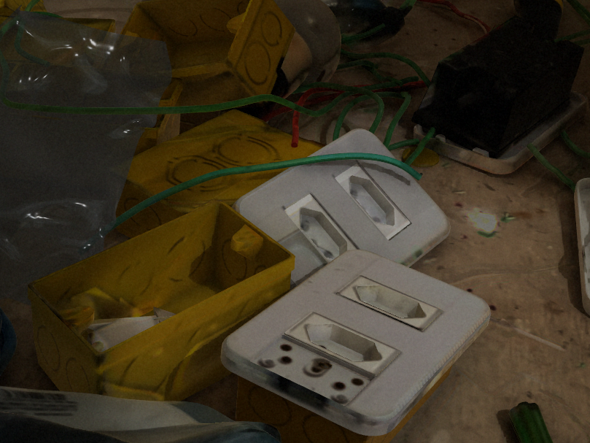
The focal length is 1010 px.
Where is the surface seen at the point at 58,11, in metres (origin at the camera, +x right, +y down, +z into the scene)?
(-0.191, -0.170, 0.818)

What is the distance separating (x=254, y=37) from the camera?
24.52 inches

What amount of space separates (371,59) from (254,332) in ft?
1.287

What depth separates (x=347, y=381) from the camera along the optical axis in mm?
416

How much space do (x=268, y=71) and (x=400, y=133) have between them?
0.361 ft

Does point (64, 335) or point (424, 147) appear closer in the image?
point (64, 335)

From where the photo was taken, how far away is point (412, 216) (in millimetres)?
578

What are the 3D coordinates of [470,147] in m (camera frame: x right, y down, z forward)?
(0.115, -0.049, 0.664)

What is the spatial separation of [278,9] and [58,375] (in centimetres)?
28.7

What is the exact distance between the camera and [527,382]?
0.499 m

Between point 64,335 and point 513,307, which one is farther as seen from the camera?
point 513,307

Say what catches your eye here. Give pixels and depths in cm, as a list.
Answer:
- black wall box (524, 85): 64.2 cm
- electrical fitting (581, 104): 71.2 cm
- white socket plate (303, 348): 43.3 cm

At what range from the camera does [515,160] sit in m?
0.652

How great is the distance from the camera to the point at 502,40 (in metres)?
0.688

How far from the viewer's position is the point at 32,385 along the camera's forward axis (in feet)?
1.567

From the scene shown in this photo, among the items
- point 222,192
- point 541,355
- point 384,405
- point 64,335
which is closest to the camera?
point 384,405

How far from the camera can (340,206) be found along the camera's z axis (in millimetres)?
557

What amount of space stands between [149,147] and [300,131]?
0.431 feet
